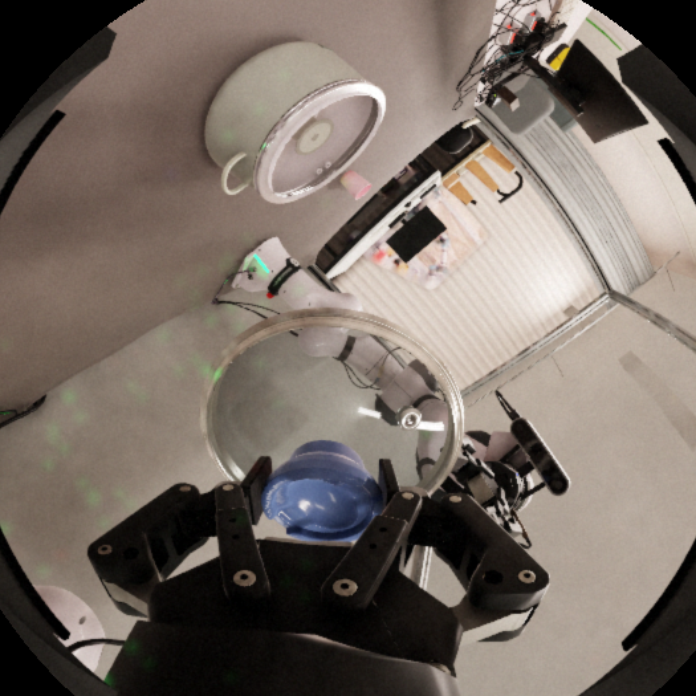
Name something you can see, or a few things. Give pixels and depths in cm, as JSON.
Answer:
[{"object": "cooking pot", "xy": [237, 139], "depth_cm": 29.5}]

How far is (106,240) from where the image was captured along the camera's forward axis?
0.337m

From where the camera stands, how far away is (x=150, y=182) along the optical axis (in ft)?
1.078

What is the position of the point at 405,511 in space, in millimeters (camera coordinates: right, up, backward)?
(20, -59, -95)

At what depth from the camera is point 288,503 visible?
0.132 metres

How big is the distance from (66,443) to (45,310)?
28.9 cm

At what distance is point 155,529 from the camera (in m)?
0.076

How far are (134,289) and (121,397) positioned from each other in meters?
0.253

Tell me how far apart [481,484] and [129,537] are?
1.040 ft

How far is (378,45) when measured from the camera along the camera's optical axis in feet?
1.166

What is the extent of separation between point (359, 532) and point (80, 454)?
0.633 metres

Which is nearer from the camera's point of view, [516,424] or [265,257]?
[516,424]

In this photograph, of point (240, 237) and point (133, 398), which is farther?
point (240, 237)

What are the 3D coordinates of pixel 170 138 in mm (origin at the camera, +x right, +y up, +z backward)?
(-244, 291, -289)

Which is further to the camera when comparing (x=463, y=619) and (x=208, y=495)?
(x=208, y=495)

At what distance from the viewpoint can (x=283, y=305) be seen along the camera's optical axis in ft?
4.092

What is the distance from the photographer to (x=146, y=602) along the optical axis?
47 mm

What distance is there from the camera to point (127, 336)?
0.599 meters
